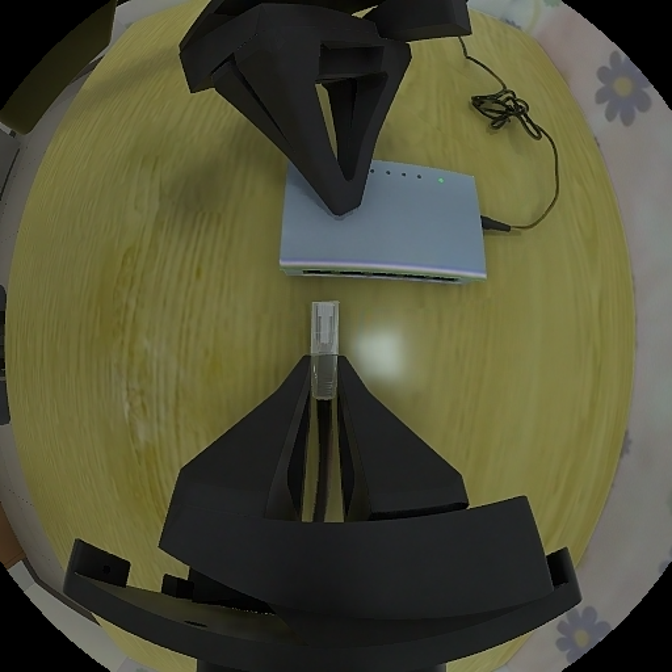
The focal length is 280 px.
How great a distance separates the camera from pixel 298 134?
73mm

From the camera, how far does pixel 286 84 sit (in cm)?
5.4

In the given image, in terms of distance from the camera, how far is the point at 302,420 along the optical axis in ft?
0.333

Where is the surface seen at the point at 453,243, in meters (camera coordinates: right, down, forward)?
(0.056, -0.044, 0.120)

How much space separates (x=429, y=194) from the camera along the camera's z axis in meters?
0.120

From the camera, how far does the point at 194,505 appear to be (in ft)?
0.123

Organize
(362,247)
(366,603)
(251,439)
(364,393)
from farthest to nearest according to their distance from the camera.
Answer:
(362,247) > (364,393) > (251,439) > (366,603)

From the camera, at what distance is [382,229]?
0.118m

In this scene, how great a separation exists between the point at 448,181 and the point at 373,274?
6.5 cm

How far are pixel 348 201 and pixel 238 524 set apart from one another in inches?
4.54

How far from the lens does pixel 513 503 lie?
38 mm

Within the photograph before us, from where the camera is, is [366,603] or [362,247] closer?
[366,603]

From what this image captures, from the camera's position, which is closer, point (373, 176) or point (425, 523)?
point (425, 523)

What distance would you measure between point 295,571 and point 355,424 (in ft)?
0.121

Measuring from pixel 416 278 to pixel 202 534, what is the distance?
13.8 cm

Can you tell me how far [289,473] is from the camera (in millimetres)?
91

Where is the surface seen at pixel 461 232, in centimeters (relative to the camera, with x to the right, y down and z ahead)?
(6.1, -5.0, 12.0)
